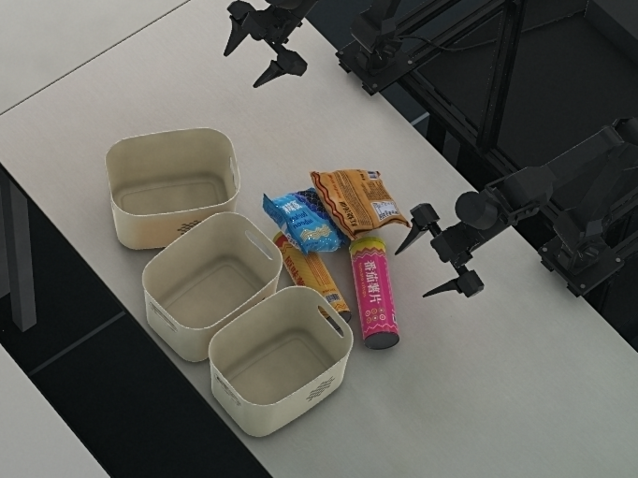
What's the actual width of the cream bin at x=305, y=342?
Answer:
0.27 m
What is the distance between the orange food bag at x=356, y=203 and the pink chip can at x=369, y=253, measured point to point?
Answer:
0.10 m
